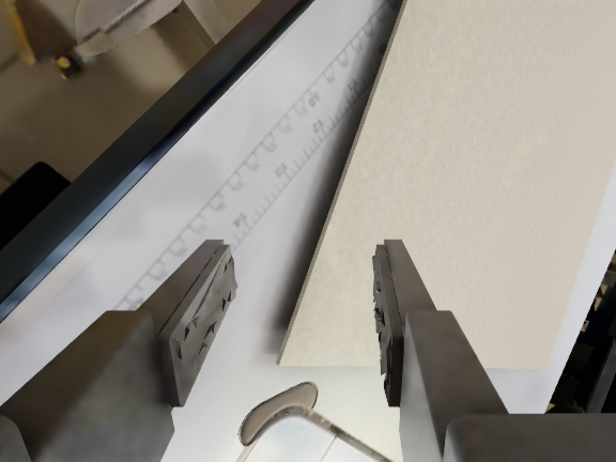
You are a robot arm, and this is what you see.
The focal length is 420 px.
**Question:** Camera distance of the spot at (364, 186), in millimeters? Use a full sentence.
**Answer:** The camera is separated from the spot at (364, 186) by 179 mm.

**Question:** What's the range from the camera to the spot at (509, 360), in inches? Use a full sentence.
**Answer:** From the viewpoint of this photo, the spot at (509, 360) is 13.7 in away.

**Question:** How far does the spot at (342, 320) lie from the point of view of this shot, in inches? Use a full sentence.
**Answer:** From the lens, the spot at (342, 320) is about 7.4 in away.

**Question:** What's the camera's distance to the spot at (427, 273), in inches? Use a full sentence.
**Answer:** The distance from the camera to the spot at (427, 273) is 9.0 in.

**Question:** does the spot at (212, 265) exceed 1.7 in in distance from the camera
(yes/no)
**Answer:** Yes

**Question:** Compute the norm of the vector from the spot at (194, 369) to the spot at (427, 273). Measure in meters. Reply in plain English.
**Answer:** Straight-line distance, the spot at (194, 369) to the spot at (427, 273): 0.172 m.

